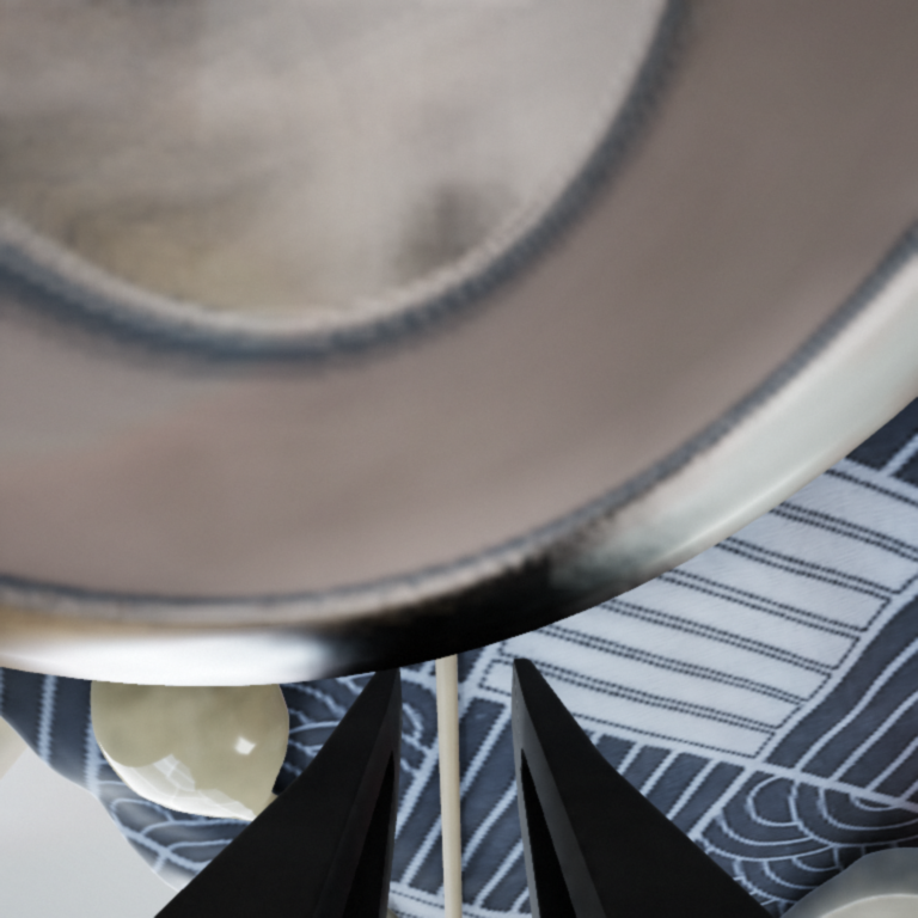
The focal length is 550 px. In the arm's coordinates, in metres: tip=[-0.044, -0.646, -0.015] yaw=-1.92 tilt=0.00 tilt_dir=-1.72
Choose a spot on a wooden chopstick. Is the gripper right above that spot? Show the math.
Wooden chopstick: at (451, 795)
Going straight down, the gripper lands at: (456, 642)
Error right in the picture ~ -0.002 m
Error up in the picture ~ -0.045 m
Picture right, in the arm's axes = (cos(yaw), sin(yaw)) = (cos(-1.92), sin(-1.92)) = (-0.342, -0.940)
Picture up, in the arm's axes = (-sin(yaw), cos(yaw)) = (0.940, -0.342)
Move = error right * picture right + error up * picture up = -0.002 * (-0.342, -0.940) + (-0.045) * (0.940, -0.342) = (-0.042, 0.017) m
New position = tip + move = (-0.044, -0.646) + (-0.042, 0.017) = (-0.086, -0.629) m
Length of the move = sqrt((-0.042)**2 + 0.017**2) = 0.045 m
Lined up (within 0.02 m)? 0.045 >= 0.02, so no
